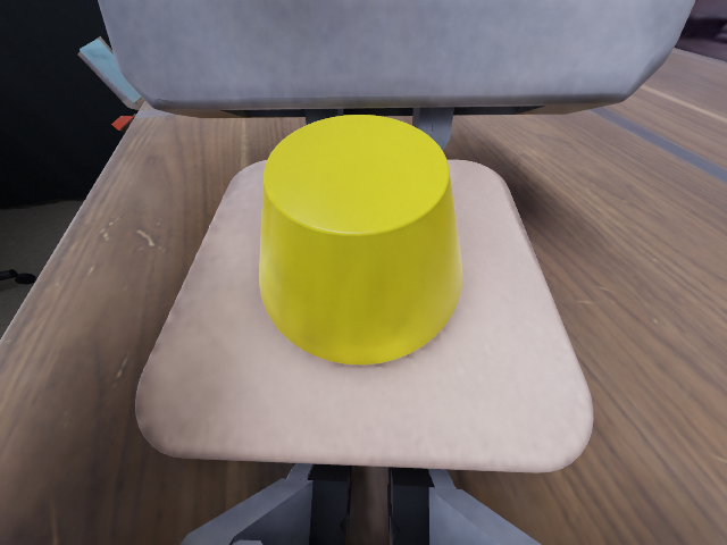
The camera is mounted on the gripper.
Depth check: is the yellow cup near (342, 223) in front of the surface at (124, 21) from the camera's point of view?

yes

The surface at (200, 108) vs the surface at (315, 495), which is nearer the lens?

surface at (315, 495)

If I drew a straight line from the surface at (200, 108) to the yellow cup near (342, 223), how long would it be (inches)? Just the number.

4.3

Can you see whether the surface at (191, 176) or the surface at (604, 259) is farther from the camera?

surface at (191, 176)

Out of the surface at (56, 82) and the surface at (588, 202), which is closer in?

surface at (588, 202)

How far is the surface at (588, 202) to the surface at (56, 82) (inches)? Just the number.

78.4

